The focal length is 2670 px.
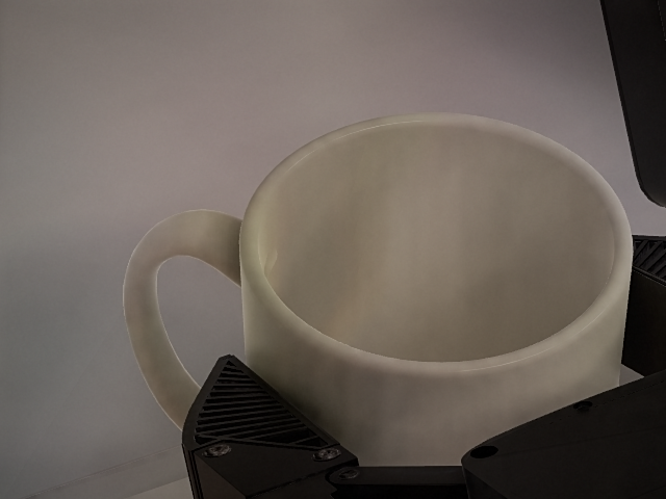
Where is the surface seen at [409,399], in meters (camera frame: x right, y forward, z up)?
(0.015, 0.537, -0.030)

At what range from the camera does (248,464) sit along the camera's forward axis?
522 mm

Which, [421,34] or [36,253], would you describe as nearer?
[36,253]

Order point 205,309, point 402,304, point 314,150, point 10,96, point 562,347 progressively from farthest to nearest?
point 10,96 → point 205,309 → point 402,304 → point 314,150 → point 562,347

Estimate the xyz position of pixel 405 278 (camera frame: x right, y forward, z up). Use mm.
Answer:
(17, 620, -7)

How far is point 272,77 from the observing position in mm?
767

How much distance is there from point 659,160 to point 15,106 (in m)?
0.38

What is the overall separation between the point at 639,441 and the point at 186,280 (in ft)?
0.85

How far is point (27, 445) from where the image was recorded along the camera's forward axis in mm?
667

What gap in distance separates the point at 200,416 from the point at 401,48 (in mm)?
248

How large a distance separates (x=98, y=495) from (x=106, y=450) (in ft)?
0.04

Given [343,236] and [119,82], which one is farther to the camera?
[119,82]

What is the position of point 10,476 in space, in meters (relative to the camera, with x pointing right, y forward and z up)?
(-0.080, 0.660, -0.056)

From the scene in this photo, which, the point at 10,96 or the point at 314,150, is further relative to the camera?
the point at 10,96

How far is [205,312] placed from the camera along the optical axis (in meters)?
0.70

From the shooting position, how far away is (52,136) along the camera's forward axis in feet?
2.46

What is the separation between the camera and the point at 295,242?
1.943 feet

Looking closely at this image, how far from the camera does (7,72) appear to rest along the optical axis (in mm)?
769

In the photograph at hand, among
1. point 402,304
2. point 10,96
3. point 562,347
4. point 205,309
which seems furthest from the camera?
point 10,96

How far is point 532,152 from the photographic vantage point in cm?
58.6

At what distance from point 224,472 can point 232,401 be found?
3.8 cm

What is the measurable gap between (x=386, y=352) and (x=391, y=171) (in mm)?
56

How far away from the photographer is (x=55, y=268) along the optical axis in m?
0.71
